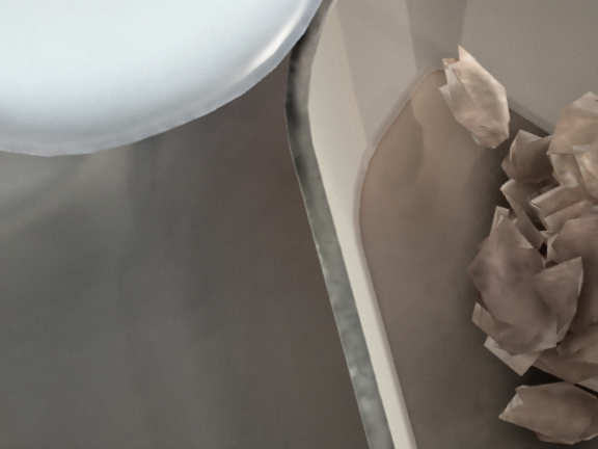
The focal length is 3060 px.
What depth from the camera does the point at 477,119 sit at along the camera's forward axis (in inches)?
23.55

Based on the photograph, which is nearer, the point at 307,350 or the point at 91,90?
the point at 91,90

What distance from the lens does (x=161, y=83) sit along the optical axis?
54.2 cm

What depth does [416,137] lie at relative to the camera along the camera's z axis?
64.0 cm

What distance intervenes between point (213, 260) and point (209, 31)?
97 millimetres

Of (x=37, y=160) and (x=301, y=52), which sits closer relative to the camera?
(x=301, y=52)

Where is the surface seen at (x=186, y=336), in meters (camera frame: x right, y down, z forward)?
(-0.023, 0.023, 0.628)

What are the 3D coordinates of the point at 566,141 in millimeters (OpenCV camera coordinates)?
(53, -16, 602)

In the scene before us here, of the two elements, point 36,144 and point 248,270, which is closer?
point 36,144

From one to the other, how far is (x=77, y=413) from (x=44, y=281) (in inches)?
1.14

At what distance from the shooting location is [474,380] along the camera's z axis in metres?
0.624

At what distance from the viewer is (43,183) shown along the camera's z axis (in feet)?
2.094

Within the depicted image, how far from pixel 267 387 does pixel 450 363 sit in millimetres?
38

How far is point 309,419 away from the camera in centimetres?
62.2

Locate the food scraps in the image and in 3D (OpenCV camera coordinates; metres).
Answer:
(549, 278), at (0.048, 0.010, 0.590)

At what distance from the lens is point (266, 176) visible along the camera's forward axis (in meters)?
0.638

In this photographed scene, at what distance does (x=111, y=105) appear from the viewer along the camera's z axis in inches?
21.32
